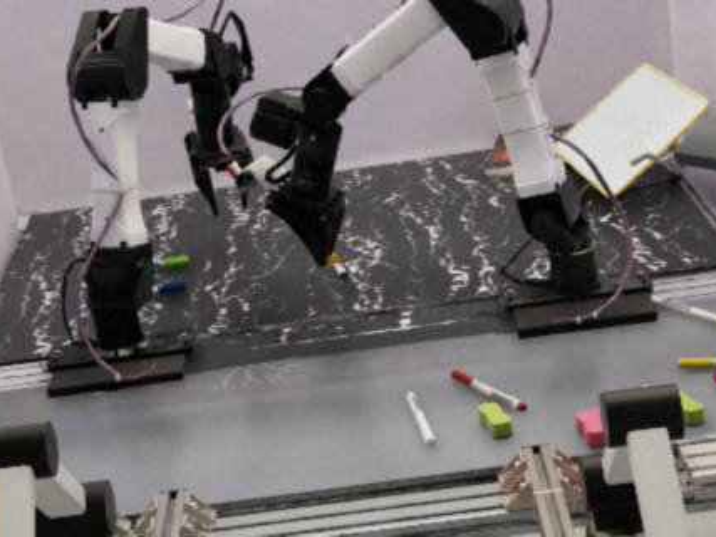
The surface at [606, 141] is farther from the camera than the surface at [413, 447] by 0.8 m.
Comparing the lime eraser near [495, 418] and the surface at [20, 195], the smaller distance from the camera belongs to the lime eraser near [495, 418].
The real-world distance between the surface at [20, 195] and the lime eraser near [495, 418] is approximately 1.4 m.
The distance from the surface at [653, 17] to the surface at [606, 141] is 0.4 m.
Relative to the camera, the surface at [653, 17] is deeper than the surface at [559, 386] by 0.9 m.
